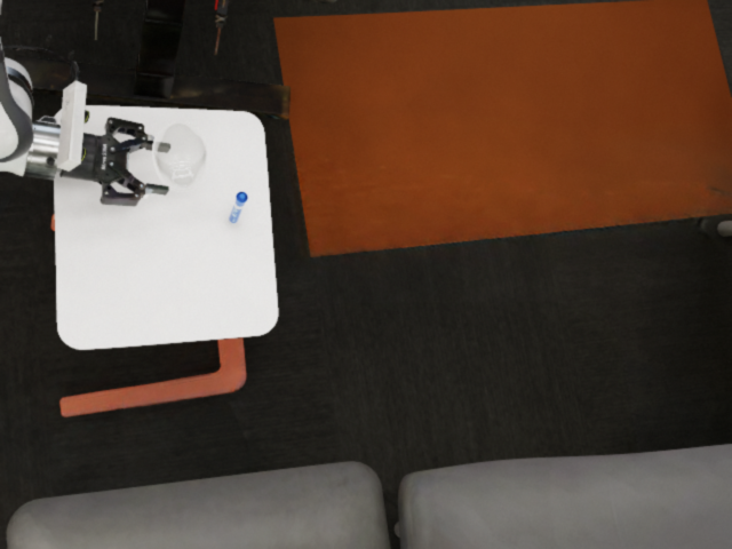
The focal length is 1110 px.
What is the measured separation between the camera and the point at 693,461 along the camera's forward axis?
7.214 ft

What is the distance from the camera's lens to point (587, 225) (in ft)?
9.020

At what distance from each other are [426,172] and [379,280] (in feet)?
0.995

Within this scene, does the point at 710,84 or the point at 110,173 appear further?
the point at 710,84

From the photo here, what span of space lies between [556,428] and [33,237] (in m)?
1.264

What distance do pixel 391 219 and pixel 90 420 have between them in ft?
2.722

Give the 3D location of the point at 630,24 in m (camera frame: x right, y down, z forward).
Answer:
(0.701, -0.662, 2.934)

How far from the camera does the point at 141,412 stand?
93.60 inches

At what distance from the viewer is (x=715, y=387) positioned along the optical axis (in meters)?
2.720

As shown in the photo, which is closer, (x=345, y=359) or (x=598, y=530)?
(x=598, y=530)

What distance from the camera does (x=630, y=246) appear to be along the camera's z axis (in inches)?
108.83

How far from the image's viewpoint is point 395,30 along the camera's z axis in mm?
2761

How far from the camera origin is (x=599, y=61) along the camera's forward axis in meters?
2.881

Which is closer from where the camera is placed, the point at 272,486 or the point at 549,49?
the point at 272,486

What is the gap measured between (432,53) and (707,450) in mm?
1176

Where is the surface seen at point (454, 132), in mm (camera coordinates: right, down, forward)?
(218, -351, 2728)

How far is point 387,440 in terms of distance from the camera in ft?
8.169
